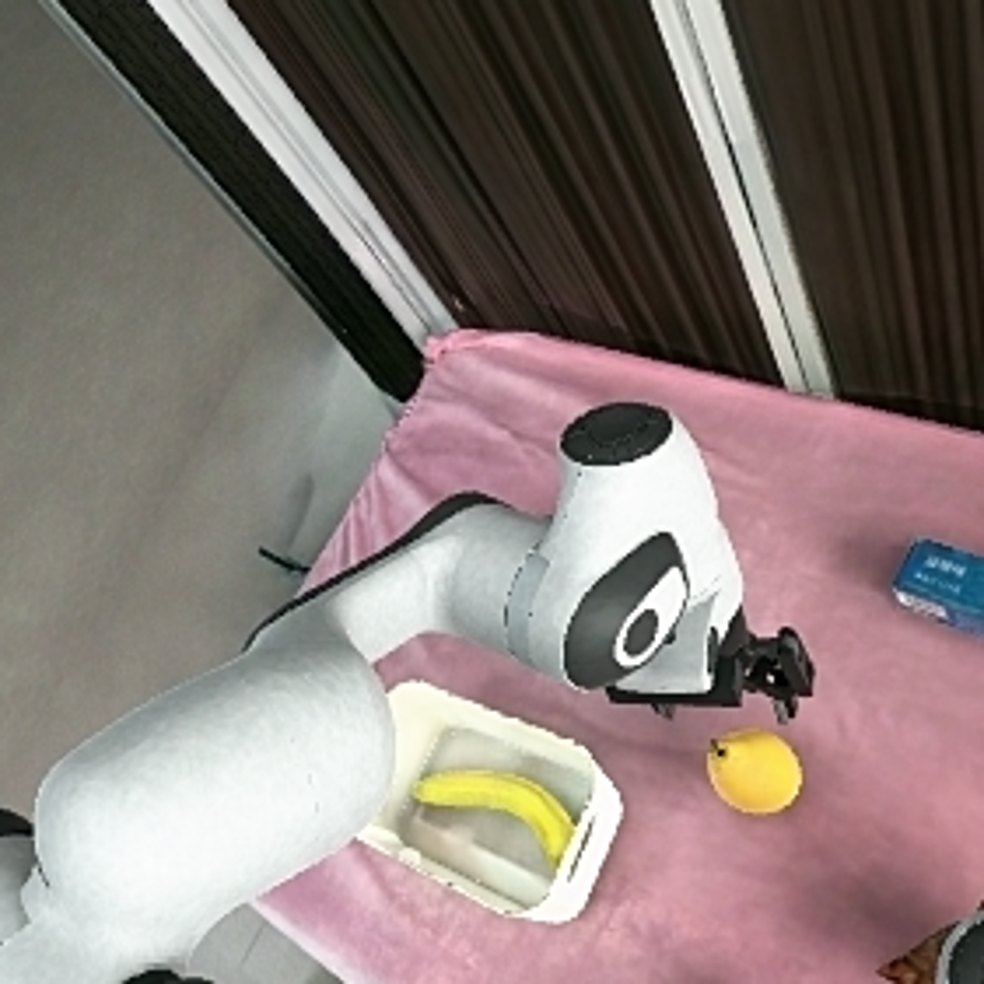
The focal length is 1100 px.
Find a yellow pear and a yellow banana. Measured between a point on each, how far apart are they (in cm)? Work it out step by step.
Yellow pear: pixel (754, 782), depth ≈ 92.2 cm
Yellow banana: pixel (460, 789), depth ≈ 109.5 cm
Offset in the image plane ≈ 23.2 cm
Depth offset = 109.5 - 92.2 = 17.3 cm
Straight-line distance = √(offset in the image plane² + depth offset²) = √(23.2² + 17.3²) = 28.9 cm
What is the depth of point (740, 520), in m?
1.105
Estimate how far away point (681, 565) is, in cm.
68.0
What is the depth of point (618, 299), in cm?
129.4
